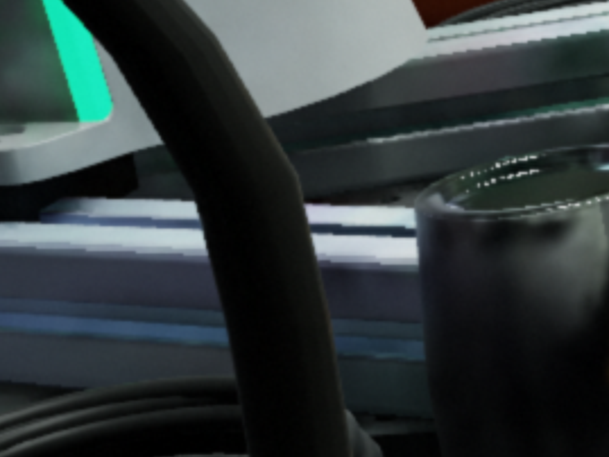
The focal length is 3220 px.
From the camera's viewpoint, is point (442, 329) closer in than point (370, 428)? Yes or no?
Yes
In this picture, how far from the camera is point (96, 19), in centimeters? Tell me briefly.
Point (96, 19) is at a depth of 51.7 centimetres.
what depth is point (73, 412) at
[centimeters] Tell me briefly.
The camera sees point (73, 412) at a depth of 74.3 centimetres.
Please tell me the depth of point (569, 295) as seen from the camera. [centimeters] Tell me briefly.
Measured from the camera, point (569, 295) is 61.7 centimetres away.
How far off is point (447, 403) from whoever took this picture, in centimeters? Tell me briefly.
Judging by eye, point (447, 403) is 63.7 centimetres from the camera.
